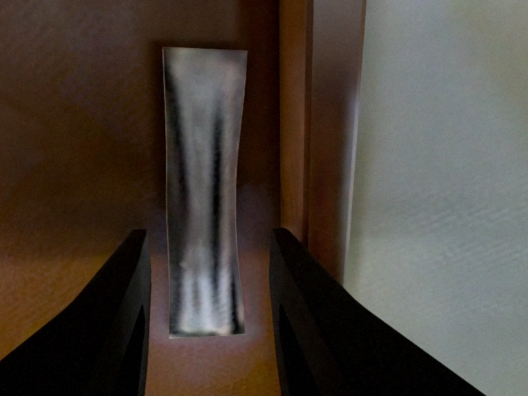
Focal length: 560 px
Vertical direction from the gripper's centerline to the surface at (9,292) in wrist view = Down
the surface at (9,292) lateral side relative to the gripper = Left
